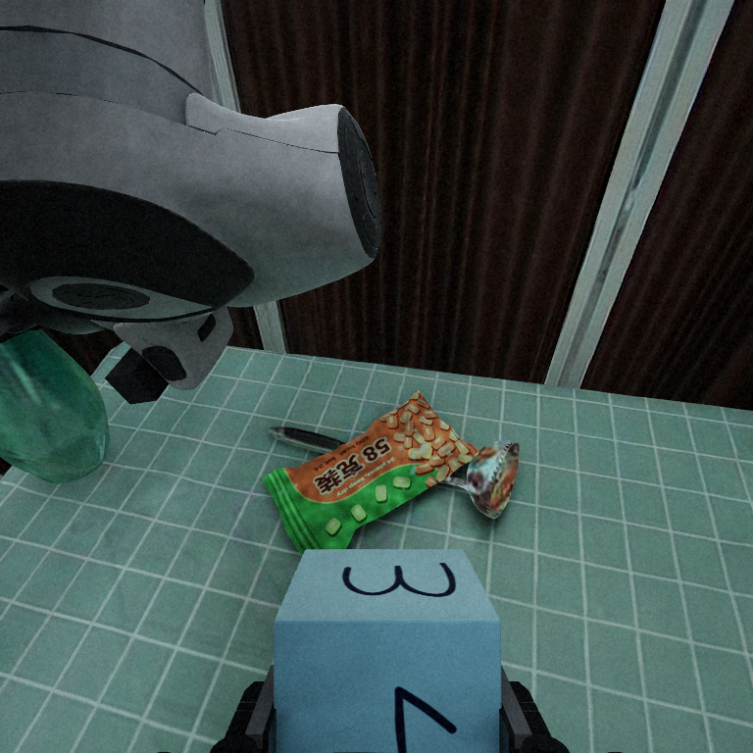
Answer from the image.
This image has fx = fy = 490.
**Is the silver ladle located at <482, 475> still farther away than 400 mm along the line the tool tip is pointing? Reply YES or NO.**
NO.

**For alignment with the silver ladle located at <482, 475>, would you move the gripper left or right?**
right

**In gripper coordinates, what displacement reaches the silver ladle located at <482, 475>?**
Right by 87 mm, up by 31 mm, forward by 246 mm.

